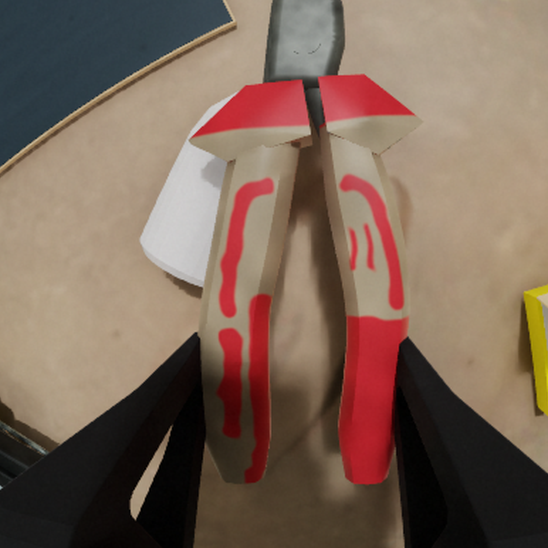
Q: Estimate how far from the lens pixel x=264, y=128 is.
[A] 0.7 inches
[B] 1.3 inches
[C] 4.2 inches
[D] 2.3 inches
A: C
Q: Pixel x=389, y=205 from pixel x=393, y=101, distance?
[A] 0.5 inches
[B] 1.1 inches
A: B
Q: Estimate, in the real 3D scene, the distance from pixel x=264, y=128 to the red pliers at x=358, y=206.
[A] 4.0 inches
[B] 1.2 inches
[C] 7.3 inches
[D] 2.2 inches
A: B
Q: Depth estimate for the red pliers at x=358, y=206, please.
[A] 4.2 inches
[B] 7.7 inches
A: A
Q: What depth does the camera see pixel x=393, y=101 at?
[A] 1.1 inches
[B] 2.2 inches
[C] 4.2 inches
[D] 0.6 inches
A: C
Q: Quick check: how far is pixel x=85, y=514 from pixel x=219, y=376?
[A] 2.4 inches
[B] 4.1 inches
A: A
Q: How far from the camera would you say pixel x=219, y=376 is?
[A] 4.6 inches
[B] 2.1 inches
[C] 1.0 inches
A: A
